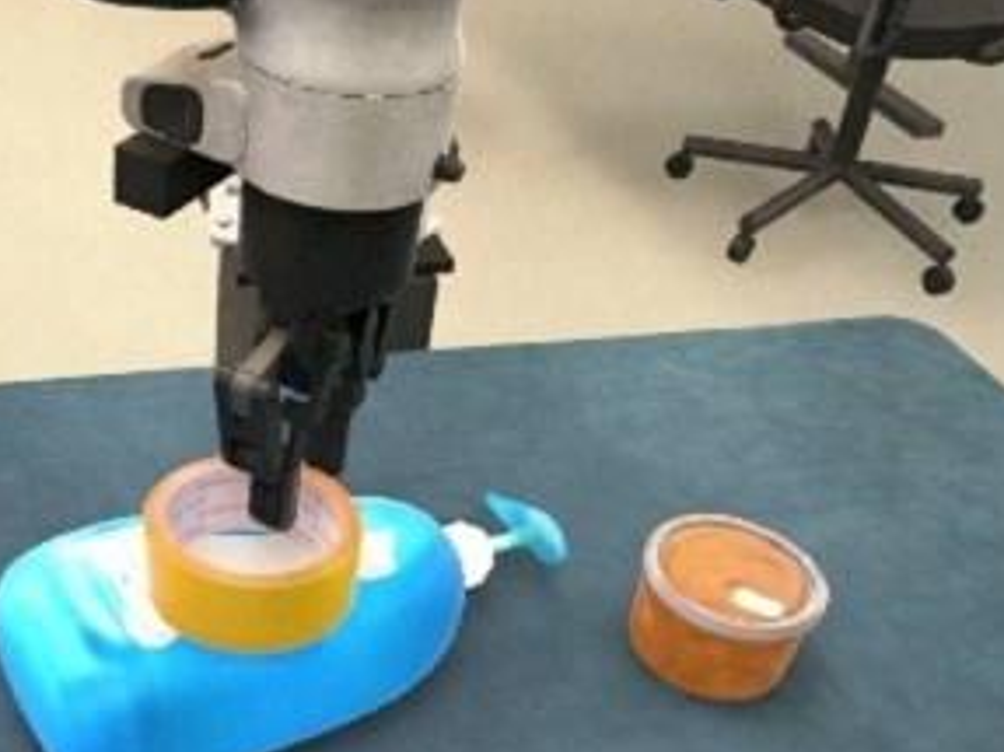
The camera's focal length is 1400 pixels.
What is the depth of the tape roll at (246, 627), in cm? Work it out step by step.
Real size: about 9.4 cm
Edges: (143, 543), (356, 570)
Size in pixels = sqrt((356 - 143)^2 + (570 - 543)^2) = 215 px
Depth = focal length * real size / size in pixels = 1400 * 9.4 / 215 = 61.2 cm
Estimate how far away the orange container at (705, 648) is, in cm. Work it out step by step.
Real size: about 7.9 cm
Edges: (630, 621), (779, 675)
Size in pixels = sqrt((779 - 630)^2 + (675 - 621)^2) = 158 px
Depth = focal length * real size / size in pixels = 1400 * 7.9 / 158 = 70.0 cm
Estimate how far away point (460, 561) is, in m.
0.707
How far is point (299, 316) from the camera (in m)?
0.570
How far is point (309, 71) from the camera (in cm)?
50.1
